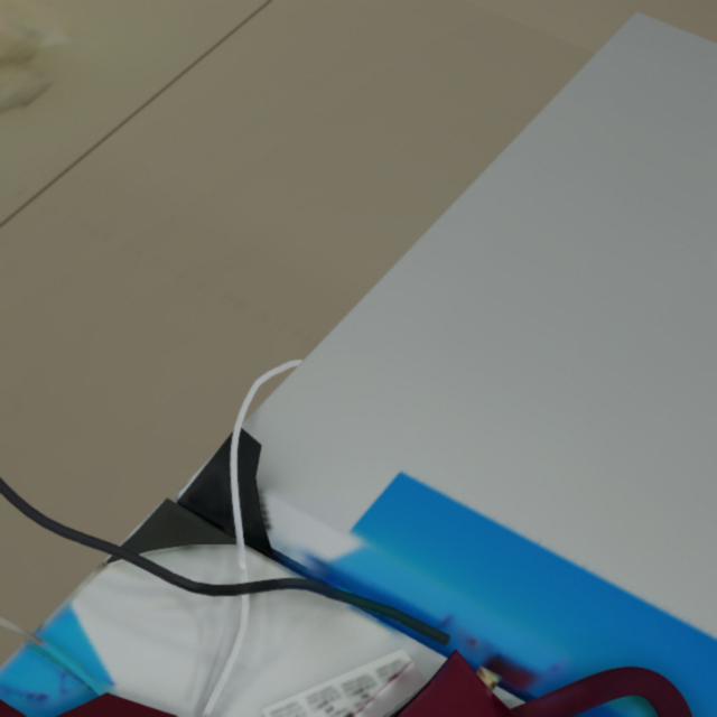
### What's the range from the camera to the spot at (418, 673) (inches)? Leave out the unit.
36.2

### depth of the spot at (612, 673)
(in inches) Leave out the unit.
35.9

### What is the Euclidean distance between the spot at (19, 499) and the spot at (612, 673) (inches)? Leave out the unit.
12.2

### What's the camera depth reading for the spot at (527, 710) (inches)? Leave out the unit.
35.0

### What is the depth value of the spot at (170, 577) (inches)? Leave out the unit.
35.2

### Estimate depth: the spot at (19, 499). (in inches) Leave out the unit.
36.5

### Depth to the spot at (410, 690), please. (in inches) Leave out the unit.
35.9

### In this picture, how far from the camera is the spot at (439, 710) (inches)? Leave out the unit.
34.7

